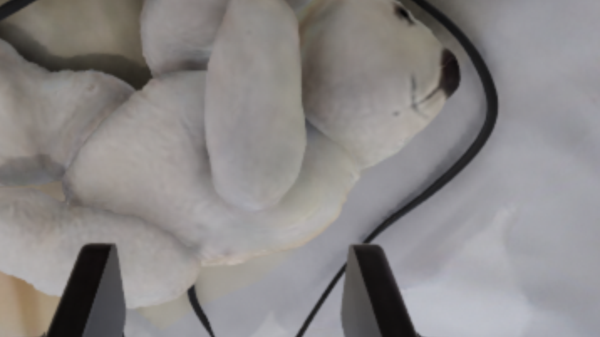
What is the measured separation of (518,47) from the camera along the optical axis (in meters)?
0.267

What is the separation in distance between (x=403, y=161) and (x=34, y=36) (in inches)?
6.82

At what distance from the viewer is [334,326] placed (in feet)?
1.154

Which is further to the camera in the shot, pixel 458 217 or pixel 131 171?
pixel 458 217

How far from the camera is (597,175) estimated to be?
12.31 inches

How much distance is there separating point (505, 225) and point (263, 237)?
6.40 inches

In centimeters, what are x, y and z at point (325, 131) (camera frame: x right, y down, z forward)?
(0.8, -1.2, 21.0)

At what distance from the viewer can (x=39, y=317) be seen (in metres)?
0.304

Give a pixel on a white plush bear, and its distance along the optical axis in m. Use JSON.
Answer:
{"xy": [253, 74], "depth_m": 0.166}

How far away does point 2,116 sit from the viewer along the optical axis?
205mm

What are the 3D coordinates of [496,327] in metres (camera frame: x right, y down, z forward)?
(0.124, 0.102, 0.375)

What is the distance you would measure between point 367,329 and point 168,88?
133mm

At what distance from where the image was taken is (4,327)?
30.4 cm

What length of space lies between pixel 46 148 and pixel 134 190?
0.134ft

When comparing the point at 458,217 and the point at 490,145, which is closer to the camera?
the point at 490,145

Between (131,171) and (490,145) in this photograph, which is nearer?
(131,171)

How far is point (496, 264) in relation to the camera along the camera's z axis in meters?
0.339

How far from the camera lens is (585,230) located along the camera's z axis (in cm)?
33.6
